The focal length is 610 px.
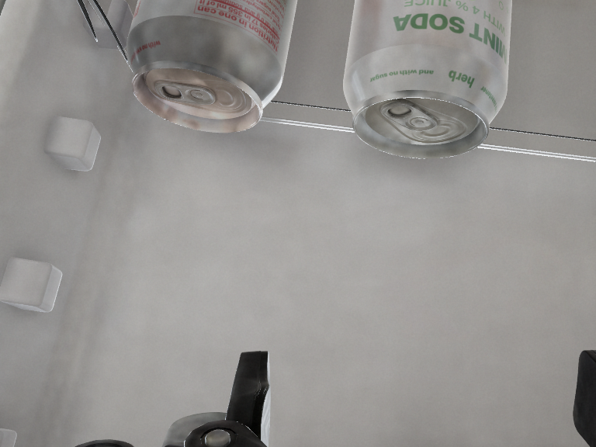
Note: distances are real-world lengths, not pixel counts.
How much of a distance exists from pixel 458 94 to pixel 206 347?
15.5 centimetres

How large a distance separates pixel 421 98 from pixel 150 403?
0.17 meters

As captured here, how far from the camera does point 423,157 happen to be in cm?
27.0

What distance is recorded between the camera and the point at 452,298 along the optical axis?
0.28 metres

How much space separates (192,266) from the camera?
11.50 inches

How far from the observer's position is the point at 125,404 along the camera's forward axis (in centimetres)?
27.2

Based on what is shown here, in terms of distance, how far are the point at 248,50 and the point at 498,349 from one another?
0.17 meters

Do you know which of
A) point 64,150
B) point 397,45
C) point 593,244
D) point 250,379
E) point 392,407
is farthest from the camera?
point 593,244

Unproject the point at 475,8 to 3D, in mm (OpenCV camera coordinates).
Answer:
(66, -80, 228)

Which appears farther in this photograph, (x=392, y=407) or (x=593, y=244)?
(x=593, y=244)

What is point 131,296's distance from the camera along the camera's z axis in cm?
28.8

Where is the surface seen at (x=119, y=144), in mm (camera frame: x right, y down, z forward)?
(-89, -39, 307)

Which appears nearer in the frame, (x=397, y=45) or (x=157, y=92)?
(x=397, y=45)

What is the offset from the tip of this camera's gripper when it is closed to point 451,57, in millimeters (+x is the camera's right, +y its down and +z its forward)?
(24, -99, 55)

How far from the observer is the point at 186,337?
0.921ft

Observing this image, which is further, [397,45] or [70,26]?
[70,26]

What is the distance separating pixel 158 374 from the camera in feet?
0.90

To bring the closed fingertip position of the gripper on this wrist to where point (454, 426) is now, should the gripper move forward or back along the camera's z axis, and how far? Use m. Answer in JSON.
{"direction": "forward", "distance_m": 0.100}

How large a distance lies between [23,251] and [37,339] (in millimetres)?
40

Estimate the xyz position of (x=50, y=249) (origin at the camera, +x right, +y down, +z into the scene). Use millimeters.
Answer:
(-105, 11, 259)

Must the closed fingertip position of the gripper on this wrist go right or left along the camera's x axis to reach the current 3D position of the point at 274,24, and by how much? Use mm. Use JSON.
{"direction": "left", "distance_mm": 41}

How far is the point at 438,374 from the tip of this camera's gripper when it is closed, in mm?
115

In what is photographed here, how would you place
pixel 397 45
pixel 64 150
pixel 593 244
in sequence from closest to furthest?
pixel 397 45, pixel 64 150, pixel 593 244

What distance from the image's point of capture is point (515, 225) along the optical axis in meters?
0.29

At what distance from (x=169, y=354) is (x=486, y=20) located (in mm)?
194

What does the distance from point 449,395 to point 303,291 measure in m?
0.08

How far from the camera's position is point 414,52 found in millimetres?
222
